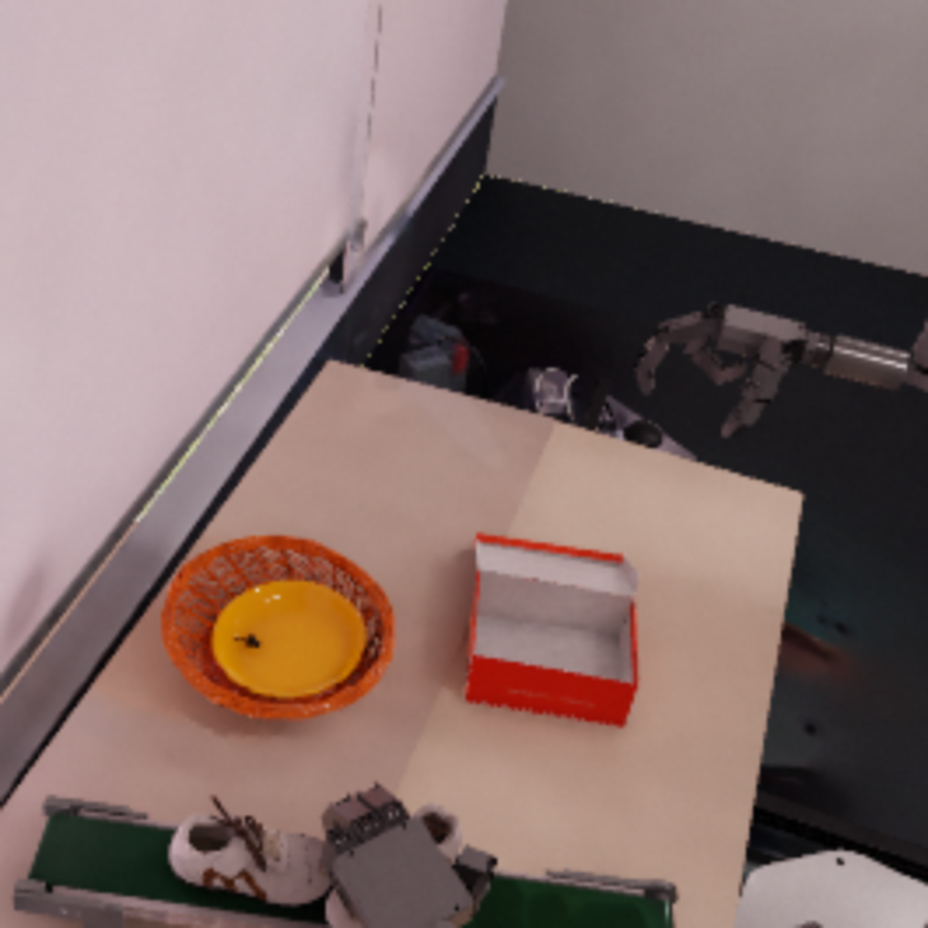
Seen from the camera, of the orange wicker basket seen at (197,674) and the green conveyor belt seen at (92,863) the further one is the orange wicker basket.
Edge to edge, the orange wicker basket seen at (197,674) spans about 0.30 m.
The width across the yellow plate seen at (302,628) works out to 0.20 m.
The camera sees the yellow plate seen at (302,628) at a depth of 1.70 m.
